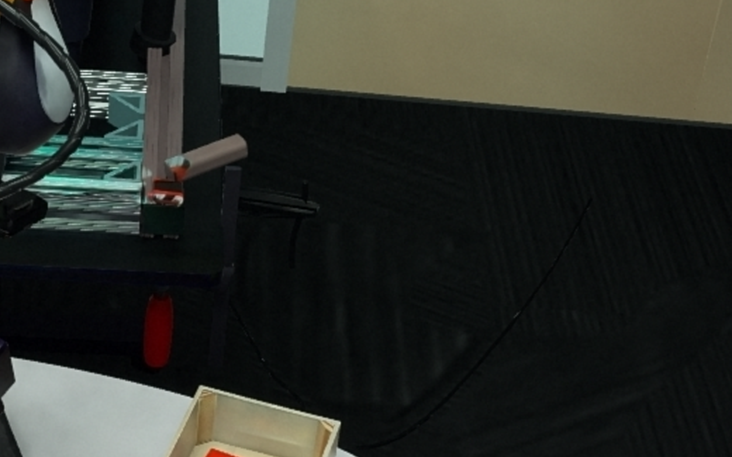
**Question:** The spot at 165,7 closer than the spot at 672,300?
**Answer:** Yes

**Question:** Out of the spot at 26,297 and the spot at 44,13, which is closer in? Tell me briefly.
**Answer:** The spot at 44,13 is nearer.

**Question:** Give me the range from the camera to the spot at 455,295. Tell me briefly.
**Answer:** That's 10.5 ft.

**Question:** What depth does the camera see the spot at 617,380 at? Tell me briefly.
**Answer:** 10.1 ft from the camera.

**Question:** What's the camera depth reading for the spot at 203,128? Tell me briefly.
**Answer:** I'd estimate 6.5 ft.

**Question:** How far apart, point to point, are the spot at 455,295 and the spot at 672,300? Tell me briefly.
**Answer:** 1.3 ft

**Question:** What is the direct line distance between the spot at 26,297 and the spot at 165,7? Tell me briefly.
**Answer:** Roughly 3.8 ft.

